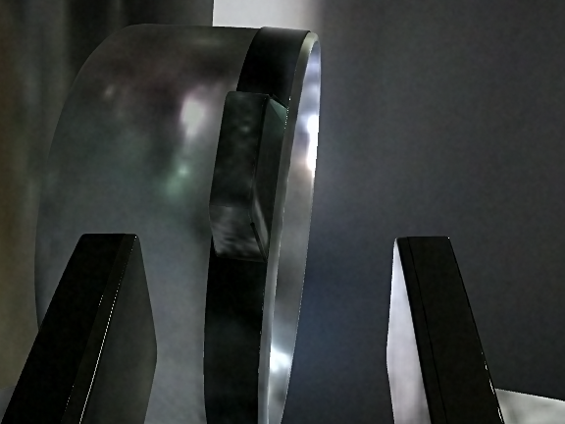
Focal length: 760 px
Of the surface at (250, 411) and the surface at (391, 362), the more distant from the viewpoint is the surface at (250, 411).
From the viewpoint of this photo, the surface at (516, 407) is 2.9in away.
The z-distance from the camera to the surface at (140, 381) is 3.7in.
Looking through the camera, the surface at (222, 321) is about 6.7in away.
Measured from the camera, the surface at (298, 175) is 11.1in away.
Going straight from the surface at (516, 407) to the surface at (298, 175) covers 8.3in.
